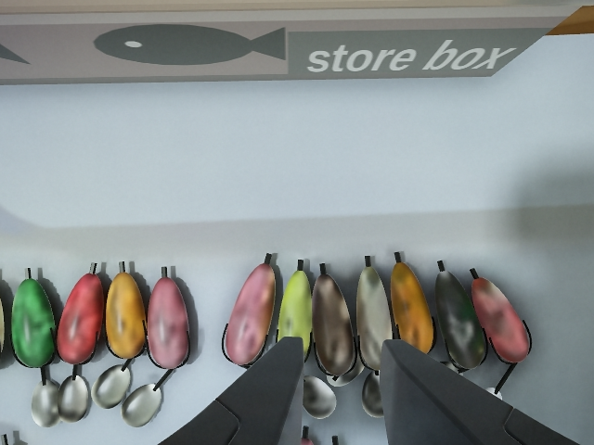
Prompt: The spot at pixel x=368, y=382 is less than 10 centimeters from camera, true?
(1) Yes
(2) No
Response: (2) No

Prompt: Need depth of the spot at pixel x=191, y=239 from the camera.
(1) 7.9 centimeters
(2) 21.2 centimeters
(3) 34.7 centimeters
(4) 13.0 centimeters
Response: (2) 21.2 centimeters

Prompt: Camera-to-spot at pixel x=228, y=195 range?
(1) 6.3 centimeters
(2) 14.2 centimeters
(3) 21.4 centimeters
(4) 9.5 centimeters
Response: (3) 21.4 centimeters

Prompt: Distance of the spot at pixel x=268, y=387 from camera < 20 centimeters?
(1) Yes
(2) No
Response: (1) Yes

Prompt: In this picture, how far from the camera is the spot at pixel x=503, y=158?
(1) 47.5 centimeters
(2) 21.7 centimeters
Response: (2) 21.7 centimeters

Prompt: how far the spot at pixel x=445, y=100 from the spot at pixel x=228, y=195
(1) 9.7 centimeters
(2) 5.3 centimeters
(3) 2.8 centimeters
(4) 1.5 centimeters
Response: (1) 9.7 centimeters

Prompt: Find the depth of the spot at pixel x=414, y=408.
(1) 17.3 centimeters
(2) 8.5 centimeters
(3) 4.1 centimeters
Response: (2) 8.5 centimeters

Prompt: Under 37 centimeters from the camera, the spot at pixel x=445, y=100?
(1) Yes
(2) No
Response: (1) Yes

